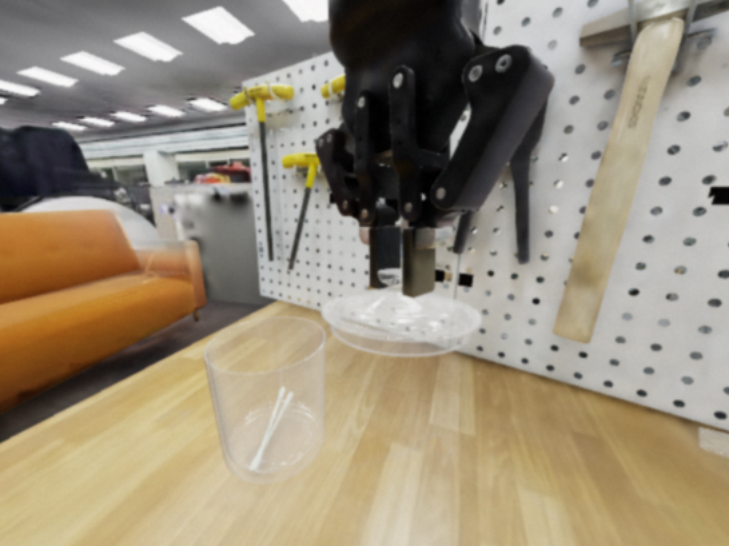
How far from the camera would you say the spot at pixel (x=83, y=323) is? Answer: 127 centimeters
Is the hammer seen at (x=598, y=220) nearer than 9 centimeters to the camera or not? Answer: no
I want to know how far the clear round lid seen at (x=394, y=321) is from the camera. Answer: 13 centimeters
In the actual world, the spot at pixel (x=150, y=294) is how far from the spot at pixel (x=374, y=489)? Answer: 196 centimeters
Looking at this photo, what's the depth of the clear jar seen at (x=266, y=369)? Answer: 25 centimeters
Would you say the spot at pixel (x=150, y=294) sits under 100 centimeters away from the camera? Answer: no
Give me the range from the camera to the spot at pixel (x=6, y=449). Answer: 21 centimeters
